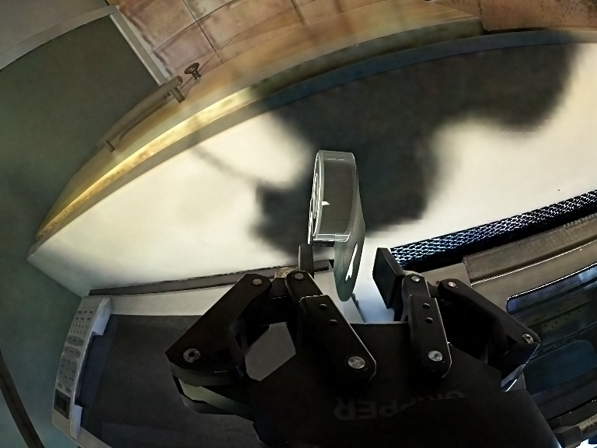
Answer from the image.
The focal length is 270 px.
Give me the side offset to the spot at column 364, row 69, measured from the fingertips. Maybe 1.7 cm right.
Give me the side offset to the spot at column 209, row 108, measured from the fingertips. Maybe 10.5 cm left.
Give me the side offset to the spot at column 81, row 246, measured from the fingertips. Maybe 35.3 cm left.
